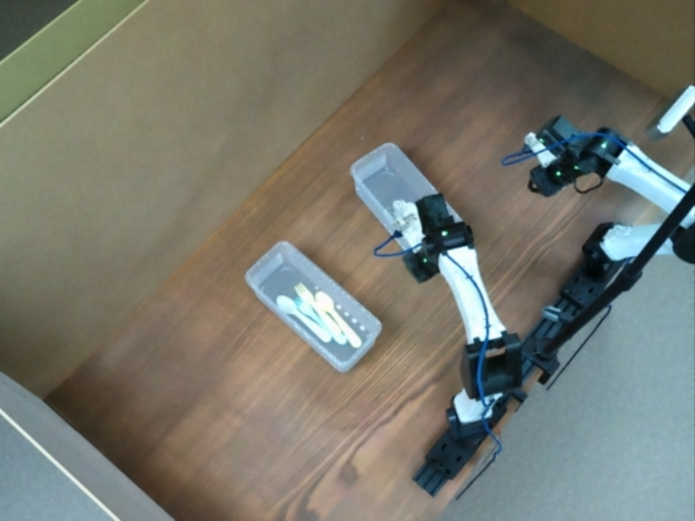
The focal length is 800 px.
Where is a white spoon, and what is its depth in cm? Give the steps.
Position in the image: (289, 308)
Edges: (276, 297), (331, 338)
Size in the image = sqrt((331 - 276)^2 + (338 - 297)^2) = 69 px
Real size: about 15.9 cm
Depth = focal length * real size / size in the image = 800 * 15.9 / 69 = 184.3 cm
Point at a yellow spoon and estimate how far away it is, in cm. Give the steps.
Position in the image: (320, 298)
Edges: (317, 293), (360, 345)
Size in the image = sqrt((360 - 317)^2 + (345 - 293)^2) = 67 px
Real size: about 16.1 cm
Depth = focal length * real size / size in the image = 800 * 16.1 / 67 = 192.2 cm
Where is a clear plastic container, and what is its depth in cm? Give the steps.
Position in the image: (392, 178)
Edges: (366, 205), (412, 164)
Size in the image = sqrt((412 - 366)^2 + (205 - 164)^2) = 62 px
Real size: about 15.1 cm
Depth = focal length * real size / size in the image = 800 * 15.1 / 62 = 194.8 cm
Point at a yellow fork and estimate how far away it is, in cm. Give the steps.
Position in the image: (336, 329)
Edges: (296, 285), (339, 335)
Size in the image = sqrt((339 - 296)^2 + (335 - 285)^2) = 66 px
Real size: about 15.9 cm
Depth = focal length * real size / size in the image = 800 * 15.9 / 66 = 192.7 cm
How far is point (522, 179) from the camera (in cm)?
199.2
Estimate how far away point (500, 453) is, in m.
2.445
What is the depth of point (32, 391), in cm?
170.8
